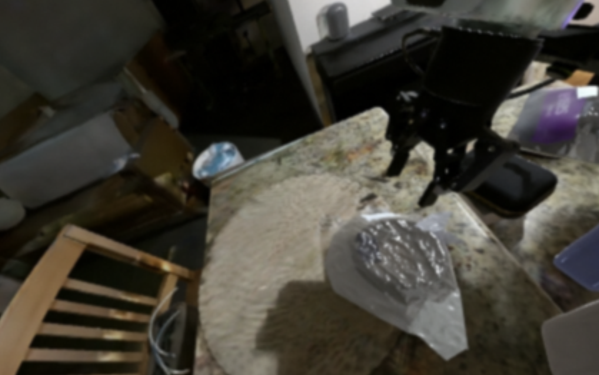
Would you say the round woven placemat at 328,349 lies more than 29 inches from where the camera is? Reply YES or NO.
NO

How far is the round woven placemat at 328,349 to the plastic bag at 415,295? Tell me briefly.
5.3 inches or so.

From the spot at 346,52, how far is the plastic package at 563,126? Tell me briefly.
Somewhere around 44.4 inches.

